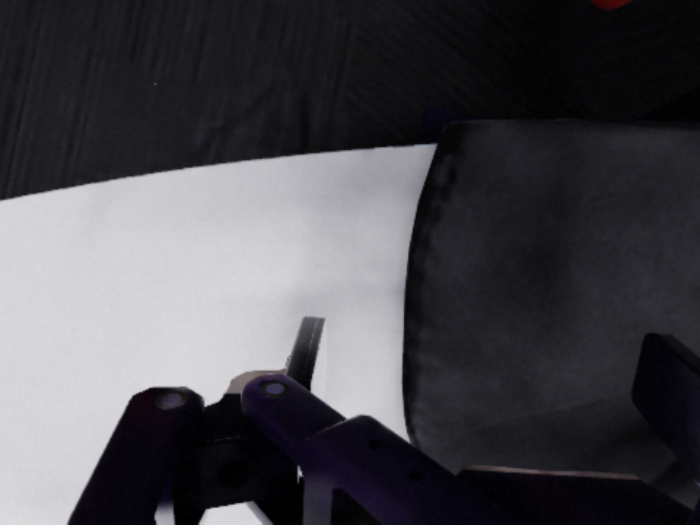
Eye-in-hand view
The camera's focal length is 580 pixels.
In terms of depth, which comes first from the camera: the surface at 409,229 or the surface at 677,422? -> The surface at 677,422.
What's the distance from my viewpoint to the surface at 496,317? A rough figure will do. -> 8 inches.
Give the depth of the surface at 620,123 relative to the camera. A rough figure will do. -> 8 inches.
